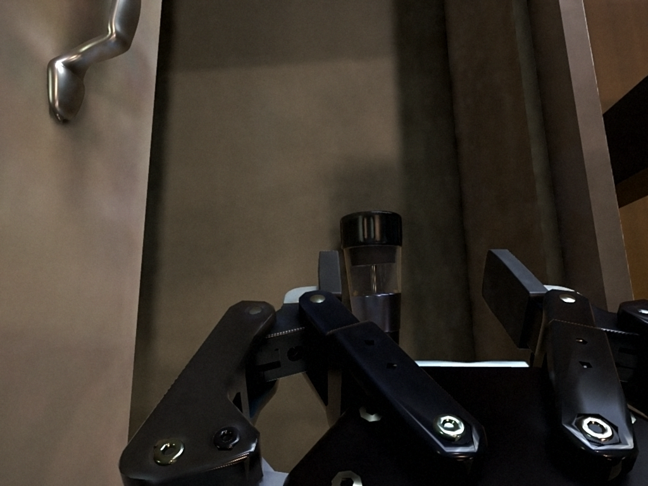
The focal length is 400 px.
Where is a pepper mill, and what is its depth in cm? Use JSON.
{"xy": [368, 247], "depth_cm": 36.6}
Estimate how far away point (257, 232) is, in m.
0.436
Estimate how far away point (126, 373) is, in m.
0.183
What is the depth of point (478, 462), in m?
0.065
